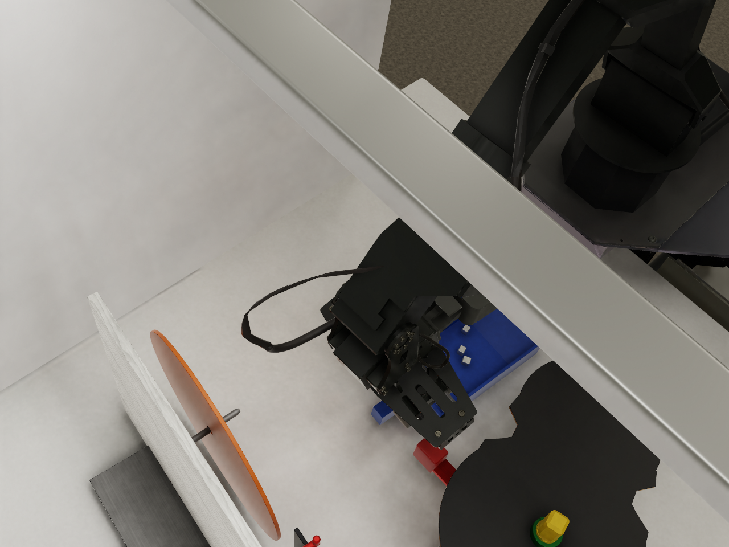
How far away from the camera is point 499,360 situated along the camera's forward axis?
80.9cm

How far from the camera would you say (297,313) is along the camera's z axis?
815 mm

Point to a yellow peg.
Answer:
(555, 518)

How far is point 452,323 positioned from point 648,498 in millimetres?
249

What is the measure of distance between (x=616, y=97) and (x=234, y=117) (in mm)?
351

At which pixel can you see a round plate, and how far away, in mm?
(197, 413), 627 mm

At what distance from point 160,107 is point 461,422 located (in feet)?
1.10

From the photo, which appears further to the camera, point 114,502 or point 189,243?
point 189,243

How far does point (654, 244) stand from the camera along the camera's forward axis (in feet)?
2.56

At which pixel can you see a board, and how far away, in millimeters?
[143,511], 674 millimeters

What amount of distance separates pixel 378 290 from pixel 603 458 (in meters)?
0.28

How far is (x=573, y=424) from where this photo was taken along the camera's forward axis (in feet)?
2.22

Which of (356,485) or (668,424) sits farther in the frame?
(356,485)

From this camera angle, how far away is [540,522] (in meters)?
0.61

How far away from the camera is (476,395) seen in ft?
2.55

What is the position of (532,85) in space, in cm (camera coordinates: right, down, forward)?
(9.5, -10.6, 44.8)

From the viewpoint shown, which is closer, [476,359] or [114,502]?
[114,502]

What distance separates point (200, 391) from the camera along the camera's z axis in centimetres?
54.4

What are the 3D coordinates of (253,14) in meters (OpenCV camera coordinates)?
(-0.040, -0.094, 0.289)

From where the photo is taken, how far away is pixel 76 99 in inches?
21.34
